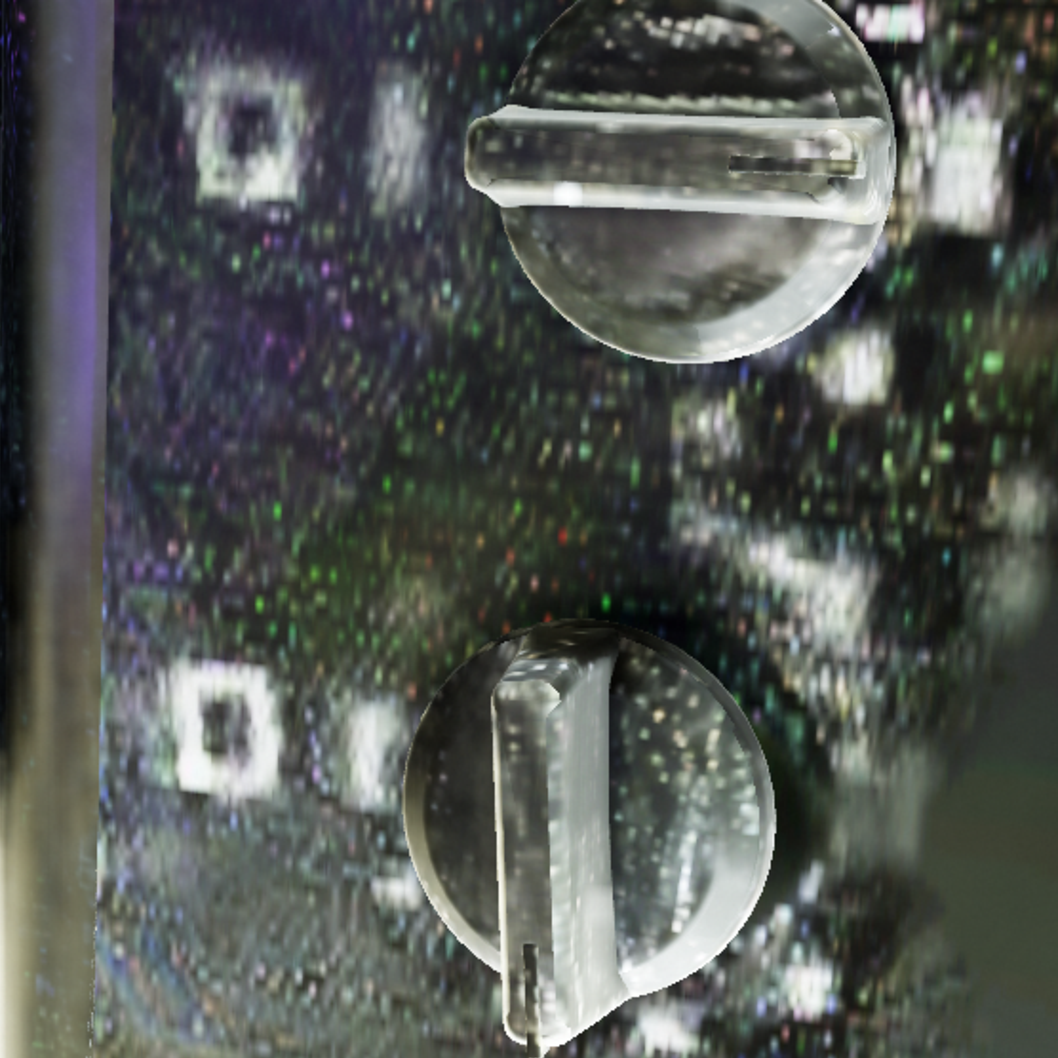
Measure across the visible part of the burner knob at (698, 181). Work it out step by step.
Real span ≈ 4.5 cm
Opposite edges: (468, 181), (893, 181)
Span in pixels = 893 - 468 = 425 px
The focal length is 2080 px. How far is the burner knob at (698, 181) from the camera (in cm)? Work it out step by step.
Depth = focal length · real span / span in pixels = 2080 · 4.5 / 425 = 22.0 cm
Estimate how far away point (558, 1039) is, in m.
0.221
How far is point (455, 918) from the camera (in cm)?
24.1
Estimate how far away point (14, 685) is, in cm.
26.7
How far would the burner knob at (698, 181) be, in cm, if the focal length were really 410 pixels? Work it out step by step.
Depth = focal length · real span / span in pixels = 410 · 4.5 / 425 = 4.3 cm
